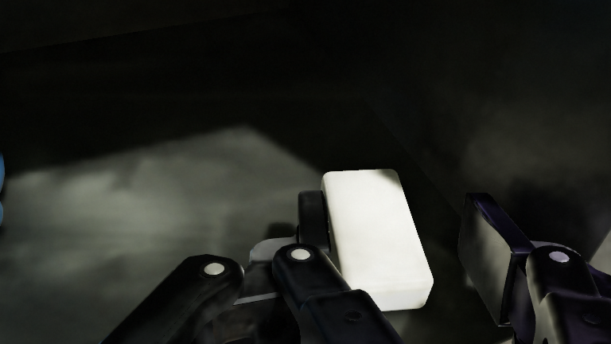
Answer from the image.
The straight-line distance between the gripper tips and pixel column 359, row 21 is 93 millimeters.
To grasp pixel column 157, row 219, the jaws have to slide left.
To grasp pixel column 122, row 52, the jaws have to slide left.
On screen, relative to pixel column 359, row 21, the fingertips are lower.
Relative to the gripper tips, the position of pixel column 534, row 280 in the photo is lower.
